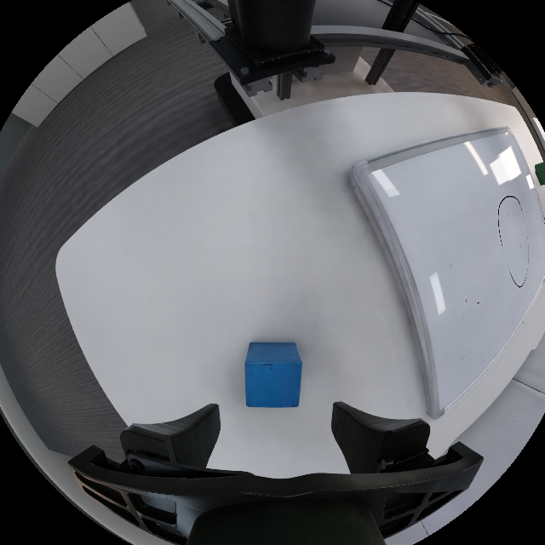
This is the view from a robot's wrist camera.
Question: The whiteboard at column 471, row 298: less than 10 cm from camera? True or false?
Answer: false

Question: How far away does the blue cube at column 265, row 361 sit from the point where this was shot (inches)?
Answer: 6.6 in

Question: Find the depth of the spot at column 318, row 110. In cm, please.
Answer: 20.7 cm

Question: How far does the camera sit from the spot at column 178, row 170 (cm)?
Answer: 20.9 cm

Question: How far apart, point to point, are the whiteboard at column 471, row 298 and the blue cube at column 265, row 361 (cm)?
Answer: 28.4 cm

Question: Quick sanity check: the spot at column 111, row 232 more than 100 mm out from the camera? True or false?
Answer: true

